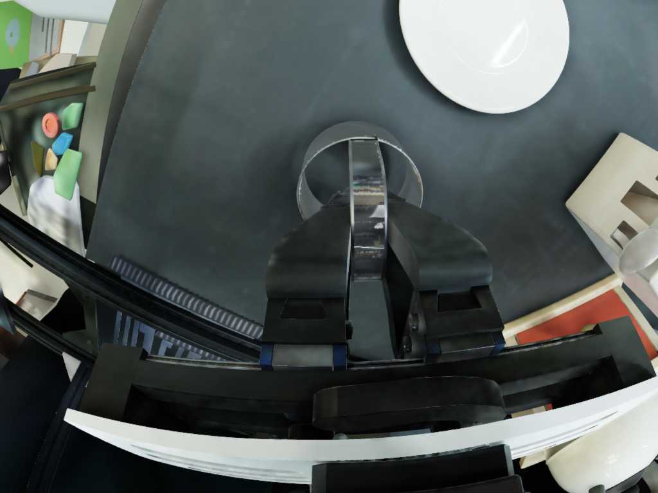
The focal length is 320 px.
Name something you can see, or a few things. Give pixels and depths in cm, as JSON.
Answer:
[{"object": "silver biscuit cutter", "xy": [365, 207], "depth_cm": 9.8}, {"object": "red toy disc", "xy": [49, 129], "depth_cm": 25.9}]

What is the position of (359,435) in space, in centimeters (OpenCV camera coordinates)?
(2.7, 16.8, 24.7)

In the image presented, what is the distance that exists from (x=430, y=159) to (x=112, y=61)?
310 mm

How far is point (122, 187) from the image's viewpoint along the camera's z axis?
0.588ft

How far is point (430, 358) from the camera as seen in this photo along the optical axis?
0.209ft

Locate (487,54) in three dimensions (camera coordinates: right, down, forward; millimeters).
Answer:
(83, -101, 131)

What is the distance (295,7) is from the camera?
12.4cm

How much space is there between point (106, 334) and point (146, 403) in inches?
11.54

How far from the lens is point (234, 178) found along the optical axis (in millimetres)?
178

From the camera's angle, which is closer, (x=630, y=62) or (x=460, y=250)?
(x=460, y=250)

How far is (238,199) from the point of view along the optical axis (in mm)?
186

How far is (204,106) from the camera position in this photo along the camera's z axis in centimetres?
15.3

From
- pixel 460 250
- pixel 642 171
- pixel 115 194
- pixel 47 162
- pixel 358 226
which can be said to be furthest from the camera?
pixel 47 162

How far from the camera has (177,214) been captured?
0.628 feet

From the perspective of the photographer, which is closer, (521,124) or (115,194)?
(521,124)

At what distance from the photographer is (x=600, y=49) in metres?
0.12

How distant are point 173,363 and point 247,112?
13.4 cm

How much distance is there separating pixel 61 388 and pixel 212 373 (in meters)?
0.41
